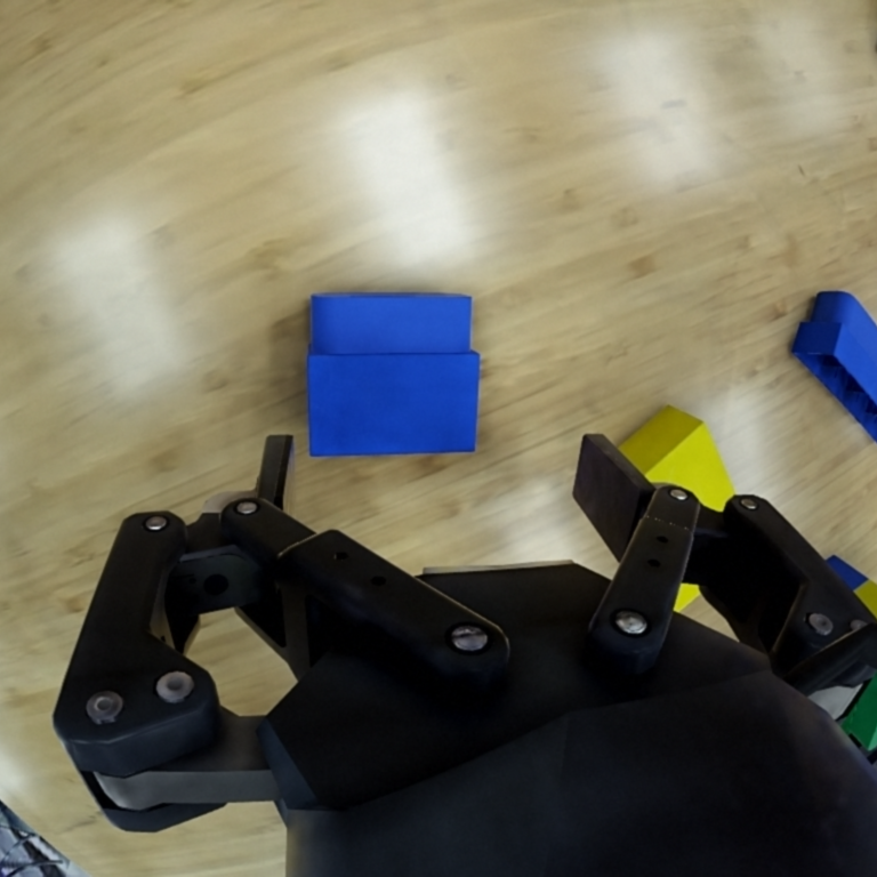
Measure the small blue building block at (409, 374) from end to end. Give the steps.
Physical size ≈ 6.2 cm
Opposite edges: (307, 374), (479, 374)
Size in pixels = 479 − 307 = 172 px
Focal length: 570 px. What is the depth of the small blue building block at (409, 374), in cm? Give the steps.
Depth = focal length × physical size ÷ size in pixels = 570 × 6.2 ÷ 172 = 20.5 cm
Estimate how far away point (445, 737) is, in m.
0.07
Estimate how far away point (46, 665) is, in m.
0.27
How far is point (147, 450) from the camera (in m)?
0.23
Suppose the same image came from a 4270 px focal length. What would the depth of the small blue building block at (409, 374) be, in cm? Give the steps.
Depth = focal length × physical size ÷ size in pixels = 4270 × 6.2 ÷ 172 = 153.9 cm
